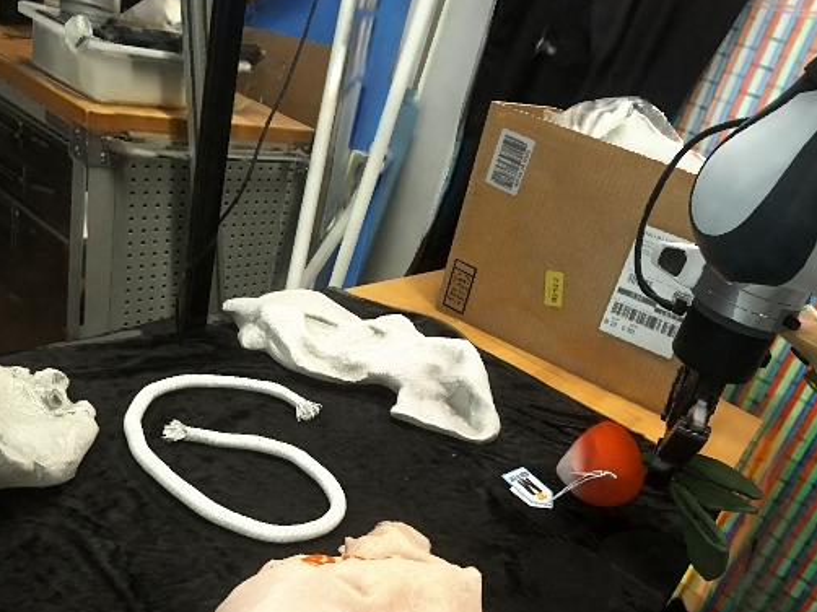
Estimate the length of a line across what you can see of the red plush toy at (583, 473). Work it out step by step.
Real size ~ 5.9 cm
Endpoints: (569, 448), (601, 505)
Apparent size = sqrt((601 - 569)**2 + (505 - 448)**2) = 65 px
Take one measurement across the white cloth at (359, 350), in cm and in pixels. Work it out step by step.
Real size ~ 33.4 cm
Endpoints: (227, 299), (494, 403)
Apparent size = sqrt((494 - 227)**2 + (403 - 299)**2) = 287 px
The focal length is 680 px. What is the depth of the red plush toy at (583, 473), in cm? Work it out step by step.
Distance = focal length * real size / apparent size = 680 * 5.9 / 65 = 61.7 cm
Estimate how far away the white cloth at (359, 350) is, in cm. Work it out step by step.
Distance = focal length * real size / apparent size = 680 * 33.4 / 287 = 79.1 cm
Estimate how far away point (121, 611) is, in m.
0.441
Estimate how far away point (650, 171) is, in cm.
85.7
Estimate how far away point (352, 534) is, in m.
0.565
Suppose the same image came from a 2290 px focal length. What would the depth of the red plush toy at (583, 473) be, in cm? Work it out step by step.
Distance = focal length * real size / apparent size = 2290 * 5.9 / 65 = 207.9 cm
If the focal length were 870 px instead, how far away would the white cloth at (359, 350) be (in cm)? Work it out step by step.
Distance = focal length * real size / apparent size = 870 * 33.4 / 287 = 101.2 cm
